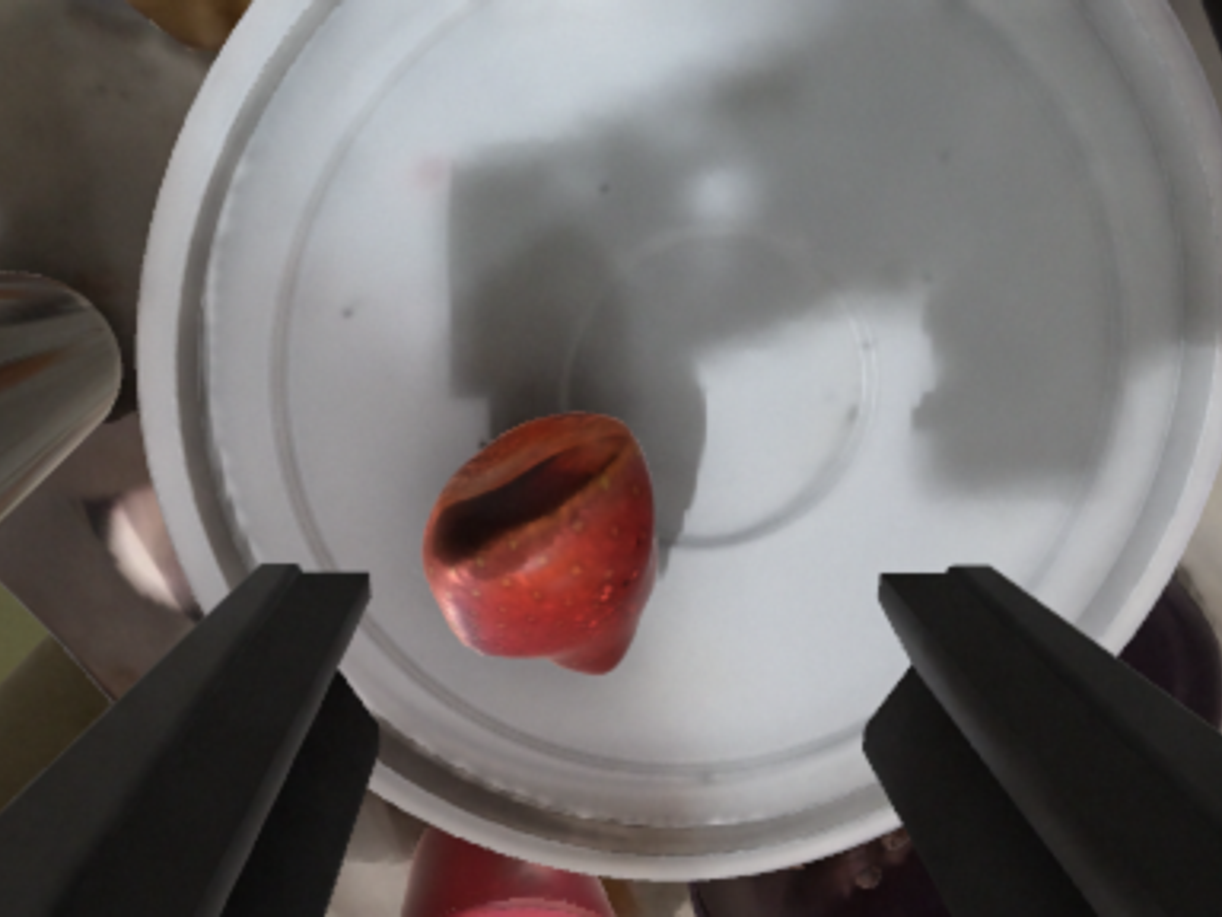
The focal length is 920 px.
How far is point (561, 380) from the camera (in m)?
0.15
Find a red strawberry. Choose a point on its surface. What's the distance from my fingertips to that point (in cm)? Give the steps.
Where the fingertips would meet: at (620, 644), depth ≈ 10.6 cm
Red strawberry: at (558, 555), depth ≈ 12.7 cm
Forward = object depth − fingertip depth = 12.7 − 10.6 = 2.1 cm
Right of the fingertips ≈ -0.7 cm
Down from the fingertips ≈ -0.8 cm
Straight-line distance = √(forward² + right² + down²) = √(2.1² + (-0.7)² + (-0.8)²) = 2.4 cm
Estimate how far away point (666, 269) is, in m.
0.15
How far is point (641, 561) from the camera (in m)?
0.13
